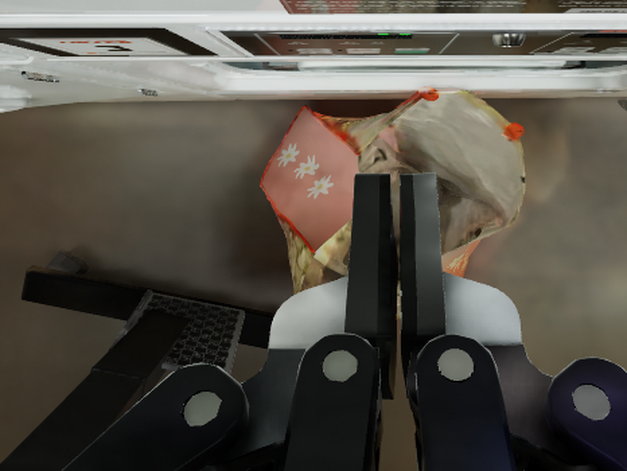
Prompt: Identify whether point column 429, row 6 is left or right of the gripper in the image.
[A] right
[B] left
Response: A

Prompt: Identify whether point column 358, row 35 is left or right of the gripper in the image.
[A] right
[B] left
Response: B

Prompt: Identify whether point column 463, row 31 is left or right of the gripper in the image.
[A] right
[B] left
Response: A

Prompt: Approach-axis distance from fingertips to point column 358, row 35, please.
[A] 18.2 inches
[B] 34.2 inches
[C] 9.7 inches
Response: C

Prompt: Would the hand remain short of point column 463, row 31 following a 20 inches forward move along its axis?
[A] No
[B] Yes
Response: A

